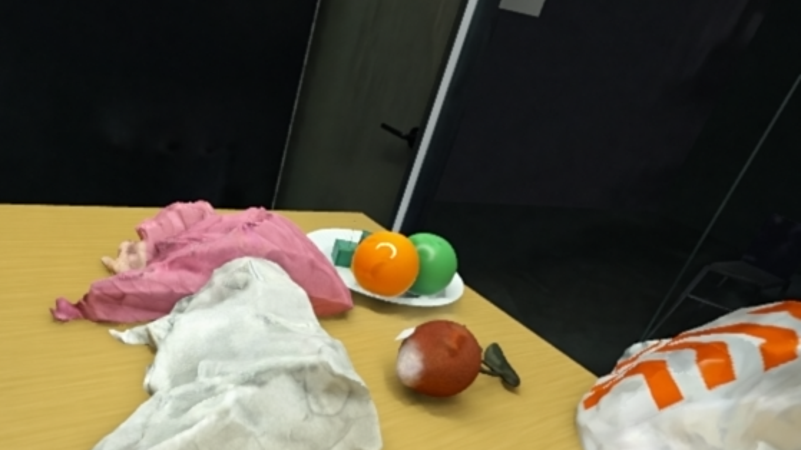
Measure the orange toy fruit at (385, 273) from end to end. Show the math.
True size ≈ 7.7 cm
Endpoints: (385, 232), (385, 298)
Size in pixels = 298 − 232 = 66 px
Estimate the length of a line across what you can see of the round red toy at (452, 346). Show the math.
True size ≈ 6.6 cm
Endpoints: (449, 321), (460, 392)
Size in pixels = √((460 − 449)² + (392 − 321)²) = 72 px
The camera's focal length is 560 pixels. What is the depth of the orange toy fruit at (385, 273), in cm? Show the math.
Depth = focal length × true size ÷ size in pixels = 560 × 7.7 ÷ 66 = 65.3 cm
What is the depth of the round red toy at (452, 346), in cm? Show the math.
Depth = focal length × true size ÷ size in pixels = 560 × 6.6 ÷ 72 = 51.3 cm
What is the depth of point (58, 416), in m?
0.397
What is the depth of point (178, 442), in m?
0.351
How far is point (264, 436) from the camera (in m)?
0.381
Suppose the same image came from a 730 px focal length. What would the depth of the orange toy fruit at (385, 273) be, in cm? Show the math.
Depth = focal length × true size ÷ size in pixels = 730 × 7.7 ÷ 66 = 85.2 cm
